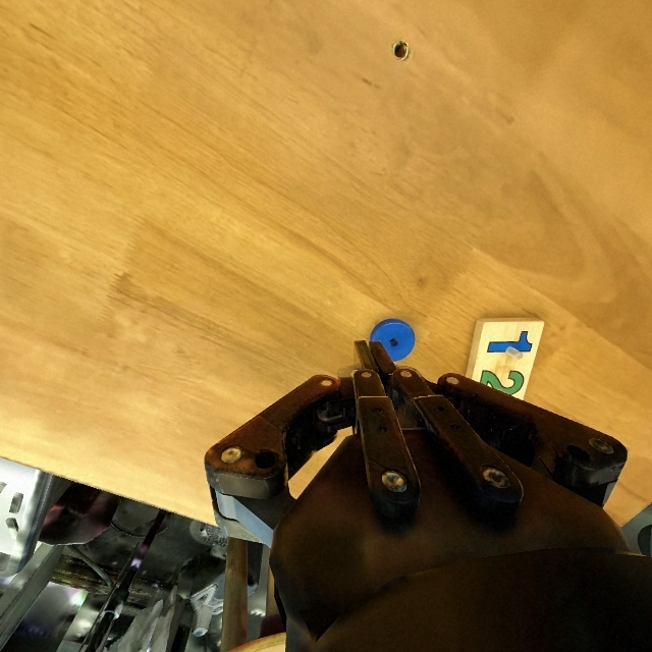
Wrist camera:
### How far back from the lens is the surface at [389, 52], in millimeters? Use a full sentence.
The estimated depth of the surface at [389, 52] from the camera is 181 mm.

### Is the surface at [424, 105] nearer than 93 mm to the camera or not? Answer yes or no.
No.

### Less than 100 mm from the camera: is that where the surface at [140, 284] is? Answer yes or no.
No.

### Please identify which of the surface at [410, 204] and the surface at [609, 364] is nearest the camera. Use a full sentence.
Between the surface at [410, 204] and the surface at [609, 364], the lens is nearest to the surface at [410, 204].

